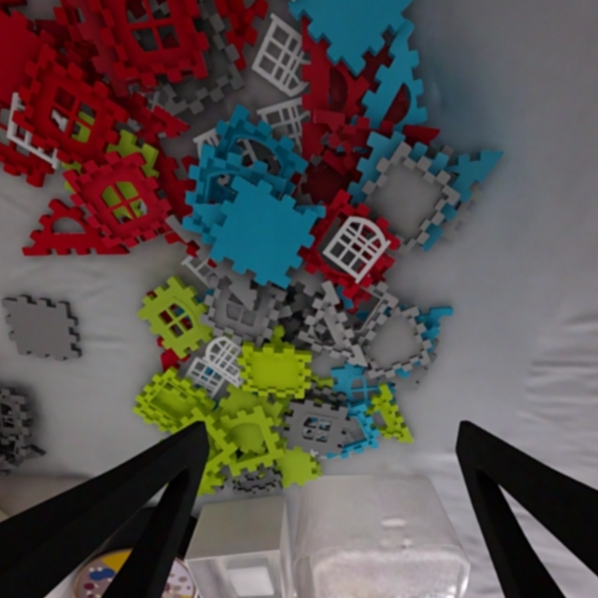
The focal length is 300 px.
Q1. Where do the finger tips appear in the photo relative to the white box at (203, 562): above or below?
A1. above

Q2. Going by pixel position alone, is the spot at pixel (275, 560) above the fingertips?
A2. no

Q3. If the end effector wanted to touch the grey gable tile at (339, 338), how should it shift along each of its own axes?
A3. right 0.5 centimetres, down 1.4 centimetres, forward 10.7 centimetres

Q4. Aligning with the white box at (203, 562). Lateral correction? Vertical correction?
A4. left 12.7 centimetres, down 25.9 centimetres

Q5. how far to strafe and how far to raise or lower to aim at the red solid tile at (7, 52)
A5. left 18.3 centimetres, up 15.7 centimetres

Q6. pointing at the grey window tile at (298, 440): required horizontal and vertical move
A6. left 2.9 centimetres, down 11.4 centimetres

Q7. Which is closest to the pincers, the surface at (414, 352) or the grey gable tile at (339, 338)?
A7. the grey gable tile at (339, 338)

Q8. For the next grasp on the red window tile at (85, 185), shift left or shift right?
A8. left

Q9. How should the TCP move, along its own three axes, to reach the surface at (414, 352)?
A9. right 6.4 centimetres, down 3.2 centimetres, forward 11.9 centimetres

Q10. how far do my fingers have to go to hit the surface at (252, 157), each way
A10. left 4.9 centimetres, up 10.4 centimetres, forward 11.7 centimetres

